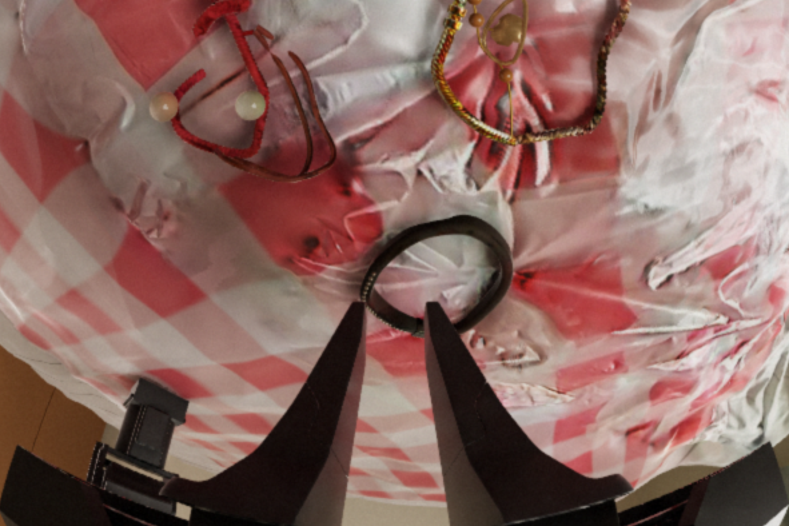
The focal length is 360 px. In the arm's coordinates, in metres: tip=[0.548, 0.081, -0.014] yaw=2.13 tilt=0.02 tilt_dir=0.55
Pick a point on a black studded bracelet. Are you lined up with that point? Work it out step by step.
Black studded bracelet: pixel (382, 306)
Going straight down, the gripper lands at: (394, 219)
Gap right in the picture: about -0.007 m
Gap up in the picture: about -0.050 m
Picture right, in the arm's axes = (cos(yaw), sin(yaw)) = (cos(2.13), sin(2.13)) = (-0.531, 0.848)
Picture up, in the arm's axes = (-sin(yaw), cos(yaw)) = (-0.848, -0.531)
Move = gap right * picture right + gap up * picture up = -0.007 * (-0.531, 0.848) + (-0.050) * (-0.848, -0.531) = (0.046, 0.021) m
Goal = tip + move = (0.548, 0.081) + (0.046, 0.021) = (0.594, 0.102) m
Distance to move = sqrt(0.046^2 + 0.021^2) = 0.051 m
Lined up (within 0.02 m)? 0.051 >= 0.02, so no
